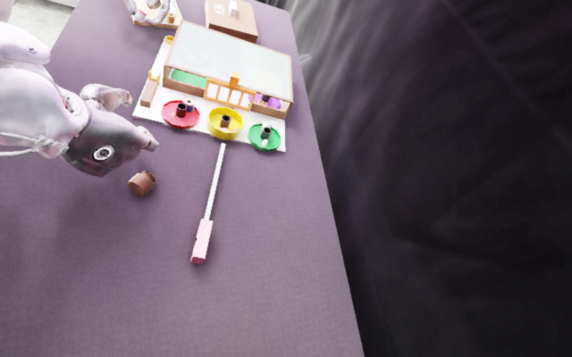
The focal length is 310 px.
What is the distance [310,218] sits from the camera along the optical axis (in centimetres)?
61.1

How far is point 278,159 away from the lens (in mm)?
673

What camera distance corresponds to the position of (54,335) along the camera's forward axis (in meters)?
0.37

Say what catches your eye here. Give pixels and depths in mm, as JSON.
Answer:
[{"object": "stopper", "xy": [139, 179], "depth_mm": 494}, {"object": "green dish", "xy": [259, 139], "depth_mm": 674}, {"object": "yellow dish", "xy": [215, 118], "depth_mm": 664}, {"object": "pink block", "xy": [205, 221], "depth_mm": 491}, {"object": "glass-topped box", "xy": [181, 69], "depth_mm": 636}, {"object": "red dish", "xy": [181, 120], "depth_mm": 626}]

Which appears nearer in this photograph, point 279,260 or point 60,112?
point 60,112

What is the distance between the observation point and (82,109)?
1.130 ft

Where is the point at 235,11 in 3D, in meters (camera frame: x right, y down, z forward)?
(-0.139, -0.461, 0.863)

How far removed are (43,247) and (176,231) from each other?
0.17 metres

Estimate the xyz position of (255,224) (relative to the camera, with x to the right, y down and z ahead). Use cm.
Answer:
(-5.5, 8.2, 55.8)

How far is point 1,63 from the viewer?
25.7cm

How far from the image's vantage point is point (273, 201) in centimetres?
60.2

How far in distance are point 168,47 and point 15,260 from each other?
21.59 inches

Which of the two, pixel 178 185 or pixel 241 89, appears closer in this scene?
pixel 178 185

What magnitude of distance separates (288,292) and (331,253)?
0.12m

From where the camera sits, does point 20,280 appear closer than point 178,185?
Yes

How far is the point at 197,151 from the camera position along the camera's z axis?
1.991ft

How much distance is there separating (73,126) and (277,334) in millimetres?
376

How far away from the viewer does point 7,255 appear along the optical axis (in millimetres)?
400
